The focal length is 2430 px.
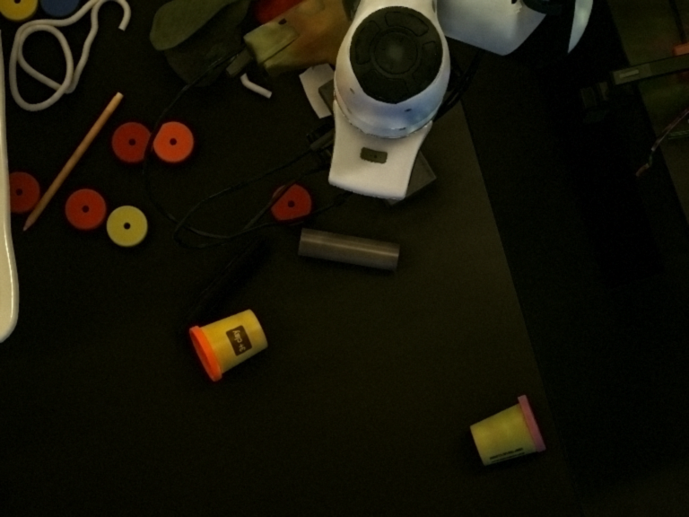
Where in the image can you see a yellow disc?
(137, 218)

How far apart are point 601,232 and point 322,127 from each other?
2.774ft

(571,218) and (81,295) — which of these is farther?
(571,218)

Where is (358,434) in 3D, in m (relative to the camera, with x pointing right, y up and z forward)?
(0.012, -0.158, 2.175)

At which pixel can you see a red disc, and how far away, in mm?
(119,143), 2181 mm

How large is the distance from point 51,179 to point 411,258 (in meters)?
0.33

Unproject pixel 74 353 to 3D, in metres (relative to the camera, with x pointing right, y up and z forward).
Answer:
(-0.241, -0.085, 2.175)

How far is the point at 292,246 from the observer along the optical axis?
2.19 meters

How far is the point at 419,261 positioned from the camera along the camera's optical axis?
2190mm

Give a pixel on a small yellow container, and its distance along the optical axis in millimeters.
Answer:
[506,428], 2136 millimeters

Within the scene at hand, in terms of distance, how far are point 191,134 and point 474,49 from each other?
0.83 meters

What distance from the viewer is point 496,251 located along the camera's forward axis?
2192 millimetres

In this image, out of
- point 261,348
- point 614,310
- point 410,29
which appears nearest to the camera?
point 410,29

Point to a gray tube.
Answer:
(350, 249)

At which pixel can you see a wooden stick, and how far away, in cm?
[39,206], 217.8 cm

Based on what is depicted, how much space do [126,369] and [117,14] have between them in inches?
12.65

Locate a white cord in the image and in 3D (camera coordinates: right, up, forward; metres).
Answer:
[40,23], at (-0.274, 0.211, 2.189)

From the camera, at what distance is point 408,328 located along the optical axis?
7.167ft

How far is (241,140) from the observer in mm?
2195

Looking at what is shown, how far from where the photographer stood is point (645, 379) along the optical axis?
9.572 ft

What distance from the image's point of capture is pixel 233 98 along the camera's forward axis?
219.8 centimetres

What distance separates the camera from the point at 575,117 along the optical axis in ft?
9.27

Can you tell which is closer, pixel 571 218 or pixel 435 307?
pixel 435 307
